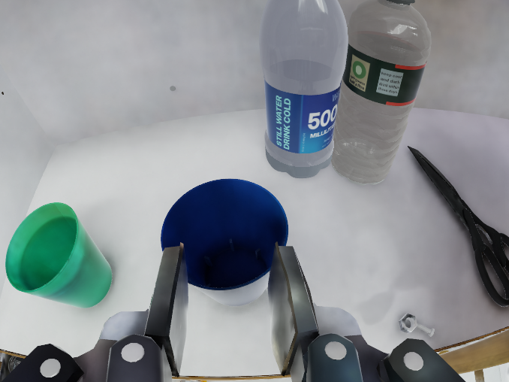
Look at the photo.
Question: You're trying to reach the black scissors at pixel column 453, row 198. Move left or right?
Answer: Right, judging by the image.

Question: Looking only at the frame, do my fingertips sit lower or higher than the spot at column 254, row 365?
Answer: The fingertips are higher in the frame.

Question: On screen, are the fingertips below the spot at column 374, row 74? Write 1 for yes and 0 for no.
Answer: 1.

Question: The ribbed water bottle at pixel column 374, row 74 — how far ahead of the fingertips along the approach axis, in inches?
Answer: Something like 4.9in.

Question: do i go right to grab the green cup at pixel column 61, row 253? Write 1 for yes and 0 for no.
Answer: 0

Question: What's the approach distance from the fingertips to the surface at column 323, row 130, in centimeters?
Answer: Looks like 16.4cm.

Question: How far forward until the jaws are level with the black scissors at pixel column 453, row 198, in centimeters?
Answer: 14.1cm more.

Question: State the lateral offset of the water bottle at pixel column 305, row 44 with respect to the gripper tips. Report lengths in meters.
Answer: Estimate: 0.054m to the right.

